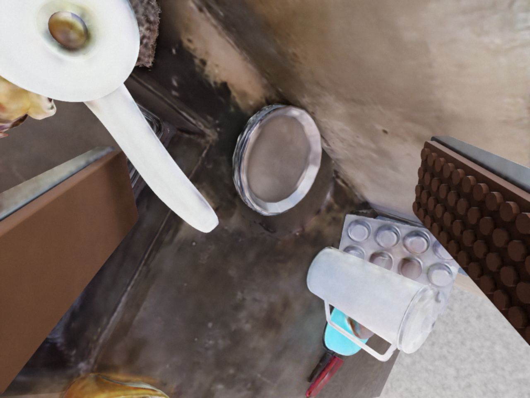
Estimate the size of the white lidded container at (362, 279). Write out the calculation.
Real size ≈ 25.7 cm
Opposite edges: (306, 279), (403, 322)
Size in the image = √((403 - 306)² + (322 - 279)²) = 106 px
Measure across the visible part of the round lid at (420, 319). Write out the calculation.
Real size ≈ 15.4 cm
Opposite edges: (406, 352), (434, 287)
Size in the image = √((434 - 406)² + (352 - 287)²) = 71 px
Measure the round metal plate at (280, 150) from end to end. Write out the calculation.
Real size ≈ 20.5 cm
Opposite edges: (263, 212), (299, 107)
Size in the image = √((299 - 263)² + (212 - 107)²) = 111 px
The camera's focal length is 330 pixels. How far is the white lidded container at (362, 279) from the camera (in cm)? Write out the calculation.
Depth = focal length · real size / size in the image = 330 · 25.7 / 106 = 80.0 cm
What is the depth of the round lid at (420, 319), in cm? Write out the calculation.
Depth = focal length · real size / size in the image = 330 · 15.4 / 71 = 71.6 cm
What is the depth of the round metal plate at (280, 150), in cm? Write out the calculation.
Depth = focal length · real size / size in the image = 330 · 20.5 / 111 = 60.9 cm
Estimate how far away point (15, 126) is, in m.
0.099
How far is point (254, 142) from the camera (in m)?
0.593
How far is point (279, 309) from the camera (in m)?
0.842
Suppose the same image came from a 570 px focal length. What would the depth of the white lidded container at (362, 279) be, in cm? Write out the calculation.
Depth = focal length · real size / size in the image = 570 · 25.7 / 106 = 138.2 cm
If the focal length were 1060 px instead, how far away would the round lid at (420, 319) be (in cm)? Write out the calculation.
Depth = focal length · real size / size in the image = 1060 · 15.4 / 71 = 229.9 cm
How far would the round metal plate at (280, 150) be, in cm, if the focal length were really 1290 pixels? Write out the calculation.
Depth = focal length · real size / size in the image = 1290 · 20.5 / 111 = 238.2 cm
